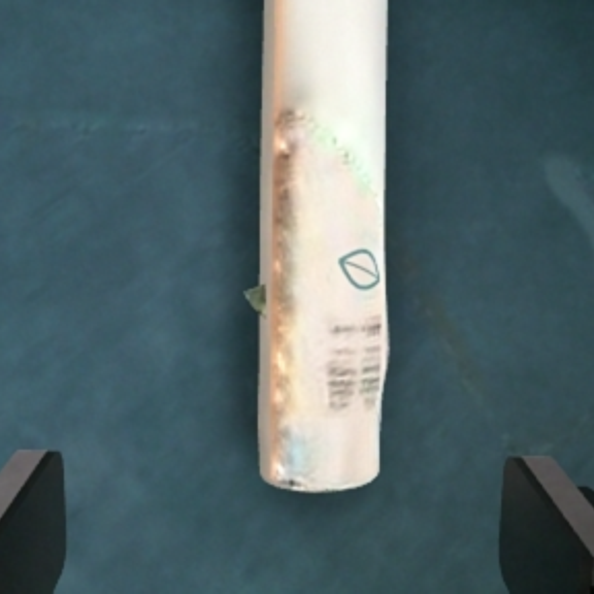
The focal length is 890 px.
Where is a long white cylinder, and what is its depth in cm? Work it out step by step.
Pixel: (345, 312)
Edge pixels: (260, 246), (383, 245)
Span in pixels = sqrt((383 - 260)^2 + (246 - 245)^2) = 123 px
Real span ≈ 3.7 cm
Depth = focal length * real span / span in pixels = 890 * 3.7 / 123 = 26.8 cm
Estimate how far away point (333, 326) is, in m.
0.258
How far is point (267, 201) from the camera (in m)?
0.266
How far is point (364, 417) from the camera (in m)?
0.264
